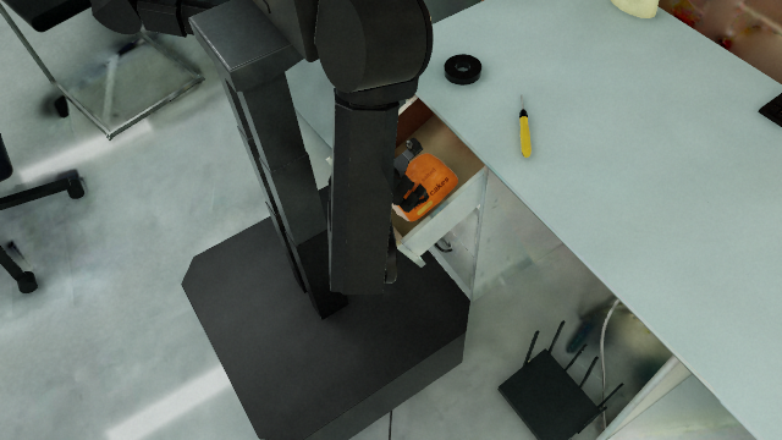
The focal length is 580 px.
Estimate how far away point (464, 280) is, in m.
1.70
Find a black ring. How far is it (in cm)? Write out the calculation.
Pixel: (474, 67)
Endpoints: (443, 69), (481, 69)
Apparent span = 481 − 443 = 38 px
Actual span ≈ 8.0 cm
Depth = focal length × actual span ÷ apparent span = 580 × 8.0 ÷ 38 = 122.1 cm
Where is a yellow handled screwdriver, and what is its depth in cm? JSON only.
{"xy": [526, 153], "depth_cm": 110.0}
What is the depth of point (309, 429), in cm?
131.5
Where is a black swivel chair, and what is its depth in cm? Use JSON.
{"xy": [22, 198], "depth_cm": 195.9}
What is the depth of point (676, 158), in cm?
109.1
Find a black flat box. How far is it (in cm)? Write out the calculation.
Pixel: (533, 401)
Endpoints: (526, 354), (591, 423)
Apparent span = √((591 − 526)² + (423 − 354)²) = 95 px
Actual span ≈ 22.6 cm
Depth = focal length × actual span ÷ apparent span = 580 × 22.6 ÷ 95 = 138.0 cm
